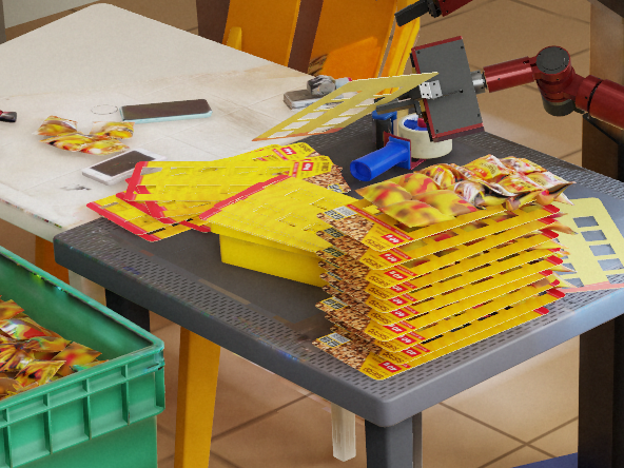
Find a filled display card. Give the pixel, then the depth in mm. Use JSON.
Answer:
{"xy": [503, 191], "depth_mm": 3712}

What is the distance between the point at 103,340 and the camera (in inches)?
155.28

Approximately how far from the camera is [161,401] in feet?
12.67

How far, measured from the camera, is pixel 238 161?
435.5 cm

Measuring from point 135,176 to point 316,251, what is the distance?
557 millimetres

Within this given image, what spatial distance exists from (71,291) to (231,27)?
1.30 m

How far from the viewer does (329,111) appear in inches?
156.78

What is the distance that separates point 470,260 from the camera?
12.156 feet

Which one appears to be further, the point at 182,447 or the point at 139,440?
the point at 182,447

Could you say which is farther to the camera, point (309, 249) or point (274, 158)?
point (274, 158)

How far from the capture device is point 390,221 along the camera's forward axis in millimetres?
3675

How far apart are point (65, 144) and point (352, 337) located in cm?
94.0

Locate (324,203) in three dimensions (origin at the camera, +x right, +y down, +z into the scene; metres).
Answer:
(0.019, -0.047, 4.021)

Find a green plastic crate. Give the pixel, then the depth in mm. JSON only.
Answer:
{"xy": [71, 451], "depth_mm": 3790}

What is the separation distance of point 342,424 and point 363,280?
4.137 ft

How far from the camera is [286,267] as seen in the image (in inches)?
155.87

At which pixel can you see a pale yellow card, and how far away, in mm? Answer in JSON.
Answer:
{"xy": [366, 86], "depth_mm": 3864}

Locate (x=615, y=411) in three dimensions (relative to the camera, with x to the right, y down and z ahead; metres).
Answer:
(0.535, 0.314, 4.489)

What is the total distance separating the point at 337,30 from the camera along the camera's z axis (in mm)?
5020

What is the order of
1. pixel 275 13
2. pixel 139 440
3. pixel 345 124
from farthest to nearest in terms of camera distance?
pixel 275 13 > pixel 345 124 > pixel 139 440

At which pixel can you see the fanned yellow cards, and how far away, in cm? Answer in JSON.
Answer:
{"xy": [310, 169], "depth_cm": 431.5}
